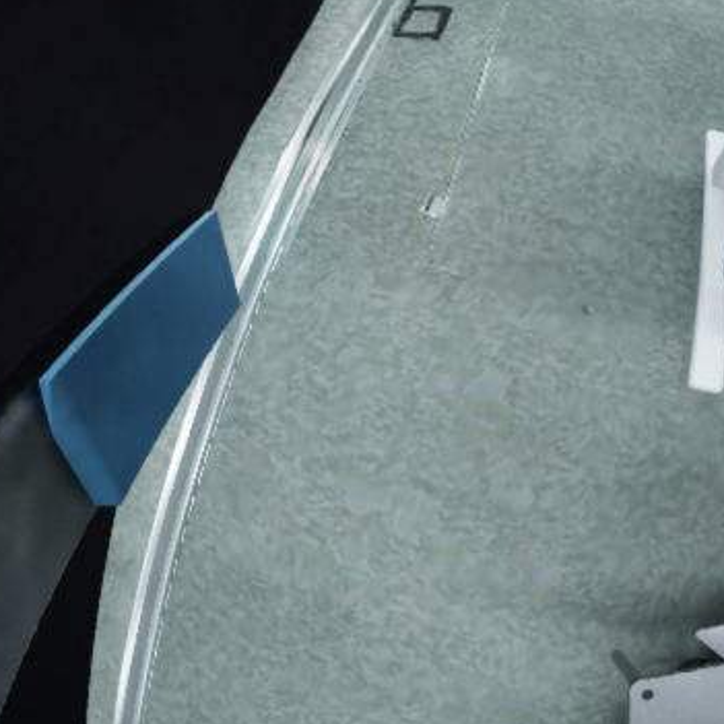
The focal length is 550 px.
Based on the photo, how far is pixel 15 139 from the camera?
1.676 ft

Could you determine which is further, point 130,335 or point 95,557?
point 95,557

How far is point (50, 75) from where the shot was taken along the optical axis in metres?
0.535

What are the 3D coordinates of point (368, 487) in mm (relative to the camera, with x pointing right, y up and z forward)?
(7, -195, 843)

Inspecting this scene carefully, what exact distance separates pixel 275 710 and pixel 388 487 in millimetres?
437

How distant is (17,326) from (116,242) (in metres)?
0.189

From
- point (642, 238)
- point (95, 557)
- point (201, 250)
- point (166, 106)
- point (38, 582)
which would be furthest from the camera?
point (642, 238)

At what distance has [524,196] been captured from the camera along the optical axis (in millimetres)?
898

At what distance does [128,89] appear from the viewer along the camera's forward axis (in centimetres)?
65.3

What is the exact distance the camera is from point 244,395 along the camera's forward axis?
0.931 m

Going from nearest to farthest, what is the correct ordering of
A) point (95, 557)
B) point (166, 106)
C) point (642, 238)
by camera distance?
point (166, 106) → point (95, 557) → point (642, 238)

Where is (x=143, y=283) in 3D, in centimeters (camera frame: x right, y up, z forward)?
(-3.2, 1.1, 7.4)

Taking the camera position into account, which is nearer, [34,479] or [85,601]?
[34,479]

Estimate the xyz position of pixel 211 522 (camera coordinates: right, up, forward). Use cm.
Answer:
(-26.2, -27.1, 89.1)

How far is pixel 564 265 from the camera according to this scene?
0.852 m

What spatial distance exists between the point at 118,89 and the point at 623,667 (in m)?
0.960

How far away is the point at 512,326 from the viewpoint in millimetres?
848

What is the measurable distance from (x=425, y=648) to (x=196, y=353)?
2.658 feet

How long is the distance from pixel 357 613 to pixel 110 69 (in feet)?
2.806

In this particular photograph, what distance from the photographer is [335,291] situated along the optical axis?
937 millimetres

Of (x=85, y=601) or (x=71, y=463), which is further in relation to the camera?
(x=85, y=601)

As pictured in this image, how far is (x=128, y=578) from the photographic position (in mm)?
905

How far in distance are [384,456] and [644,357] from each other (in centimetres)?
44.1
